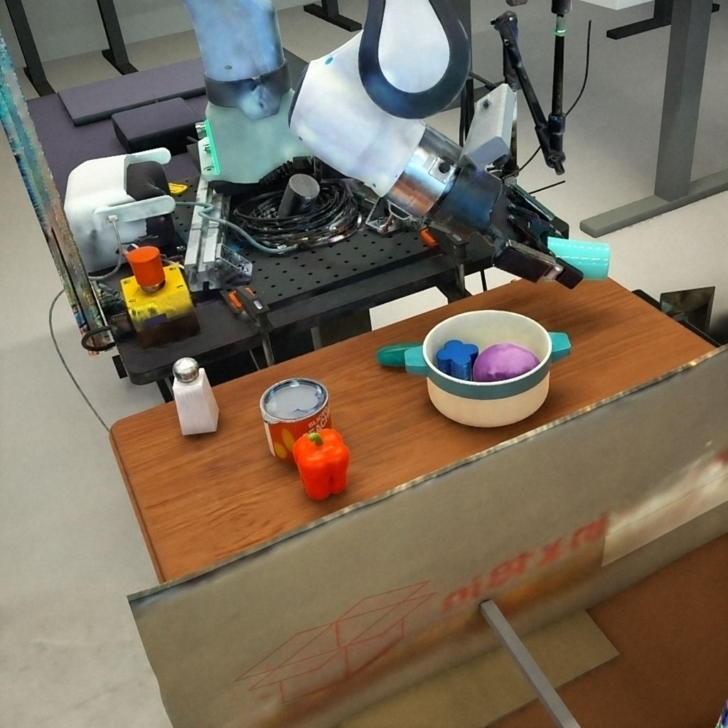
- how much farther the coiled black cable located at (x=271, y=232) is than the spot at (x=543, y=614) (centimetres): 38
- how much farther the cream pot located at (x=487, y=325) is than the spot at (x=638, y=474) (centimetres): 21
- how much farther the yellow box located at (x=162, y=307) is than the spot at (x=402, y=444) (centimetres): 18
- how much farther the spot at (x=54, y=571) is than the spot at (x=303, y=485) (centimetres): 96
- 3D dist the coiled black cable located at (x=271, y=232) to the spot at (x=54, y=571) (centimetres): 99
